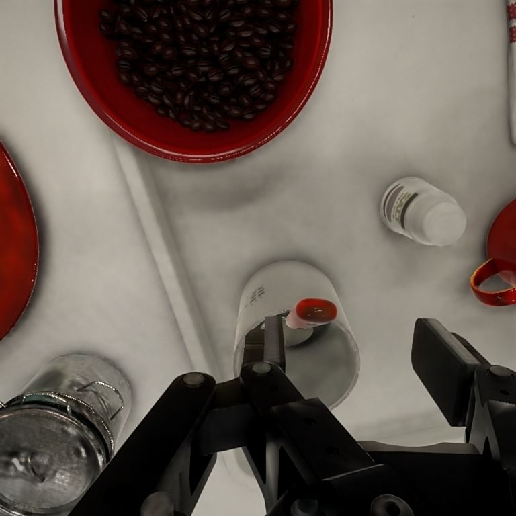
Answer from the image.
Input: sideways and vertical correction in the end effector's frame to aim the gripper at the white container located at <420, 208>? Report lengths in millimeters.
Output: right by 70 millimeters / up by 31 millimeters
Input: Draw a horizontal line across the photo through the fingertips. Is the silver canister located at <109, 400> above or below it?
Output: below
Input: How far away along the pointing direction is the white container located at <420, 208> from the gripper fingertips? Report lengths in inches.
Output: ~4.8 inches
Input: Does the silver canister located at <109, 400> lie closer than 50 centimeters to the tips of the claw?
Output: yes
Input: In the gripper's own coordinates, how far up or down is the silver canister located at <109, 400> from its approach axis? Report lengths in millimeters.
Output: down by 131 millimeters
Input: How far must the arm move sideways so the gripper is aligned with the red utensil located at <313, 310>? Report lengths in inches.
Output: left by 0.4 inches
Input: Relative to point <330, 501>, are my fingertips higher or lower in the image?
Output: higher
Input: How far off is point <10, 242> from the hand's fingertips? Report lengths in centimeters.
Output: ~28.4 centimeters
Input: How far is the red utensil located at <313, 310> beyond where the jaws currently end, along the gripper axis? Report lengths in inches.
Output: ~0.6 inches
